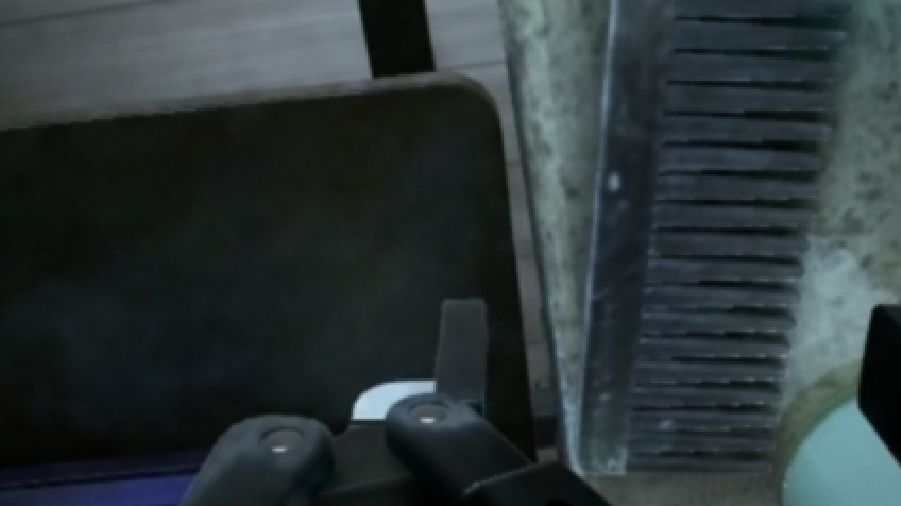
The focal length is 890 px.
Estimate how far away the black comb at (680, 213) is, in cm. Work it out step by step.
True size ≈ 6.0 cm
Edges: (593, 206), (811, 224)
Size in pixels = √((811 - 593)² + (224 - 206)²) = 219 px
Distance = focal length · true size / size in pixels = 890 · 6.0 / 219 = 24.4 cm
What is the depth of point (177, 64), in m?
1.047
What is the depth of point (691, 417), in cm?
26.5
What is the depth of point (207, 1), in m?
1.020
